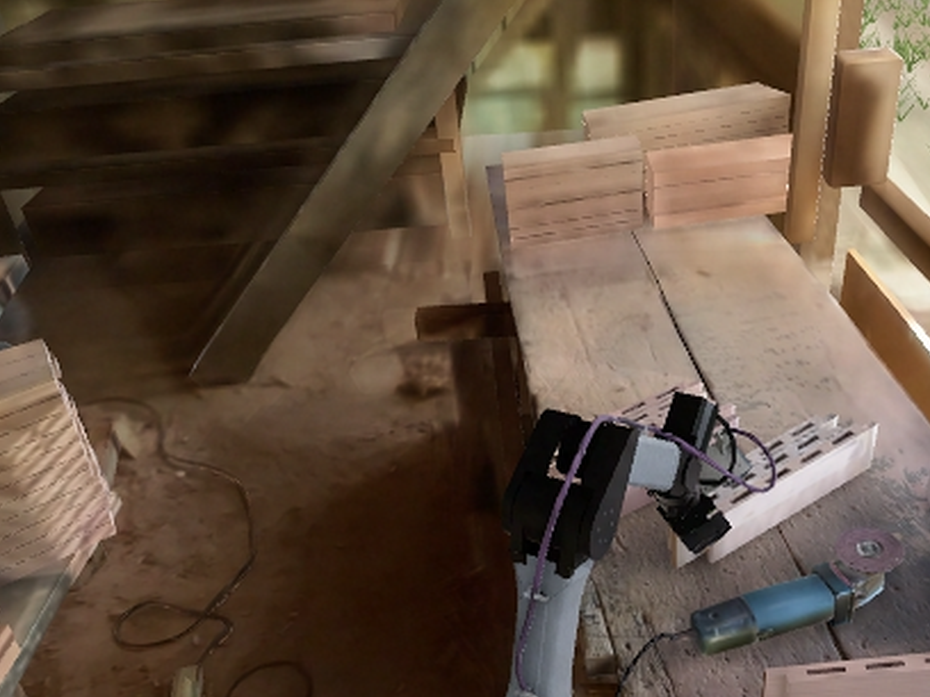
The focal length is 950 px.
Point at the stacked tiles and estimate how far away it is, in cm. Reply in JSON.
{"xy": [555, 181], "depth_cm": 212.8}
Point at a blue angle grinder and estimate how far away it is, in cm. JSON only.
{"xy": [830, 588], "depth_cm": 118.7}
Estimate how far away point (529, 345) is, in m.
1.85
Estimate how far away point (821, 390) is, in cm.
164.1
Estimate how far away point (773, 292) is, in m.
1.93
